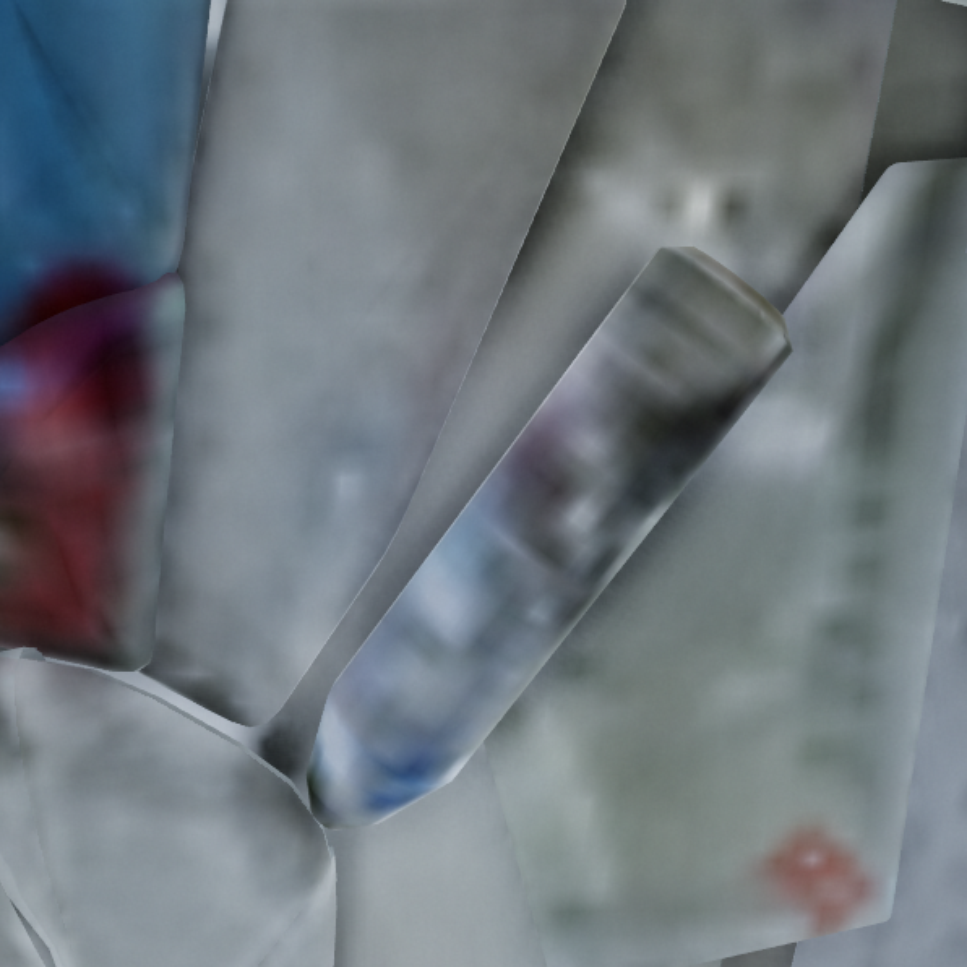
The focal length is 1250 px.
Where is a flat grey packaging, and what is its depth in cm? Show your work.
Location: (432, 109)
Opposite edges: (182, 254), (465, 377)
Size in pixels = √((465 - 182)² + (377 - 254)²) = 309 px
Real size ≈ 3.2 cm
Depth = focal length · real size / size in pixels = 1250 · 3.2 / 309 = 12.9 cm
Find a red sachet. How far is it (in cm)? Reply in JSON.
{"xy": [38, 424], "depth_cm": 12.5}
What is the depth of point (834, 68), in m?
0.129
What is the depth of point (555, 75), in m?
0.123
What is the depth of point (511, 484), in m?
0.127
